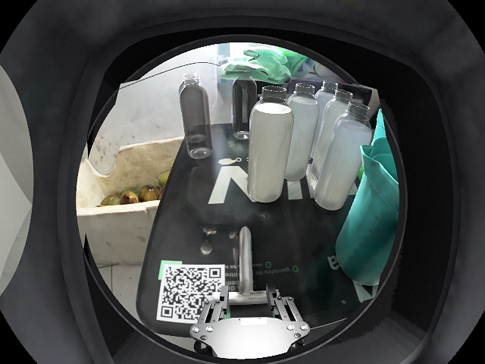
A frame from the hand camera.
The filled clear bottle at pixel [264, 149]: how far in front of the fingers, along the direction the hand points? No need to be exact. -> 0.11 metres
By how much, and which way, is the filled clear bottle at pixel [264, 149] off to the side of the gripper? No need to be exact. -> right by 0.03 metres
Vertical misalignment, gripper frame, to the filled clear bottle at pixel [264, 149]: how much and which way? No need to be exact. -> up by 0.15 metres
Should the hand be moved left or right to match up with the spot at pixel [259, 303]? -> right
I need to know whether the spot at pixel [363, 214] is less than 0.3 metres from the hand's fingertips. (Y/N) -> Y
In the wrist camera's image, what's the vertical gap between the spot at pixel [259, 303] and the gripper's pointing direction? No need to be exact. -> down by 0.04 metres
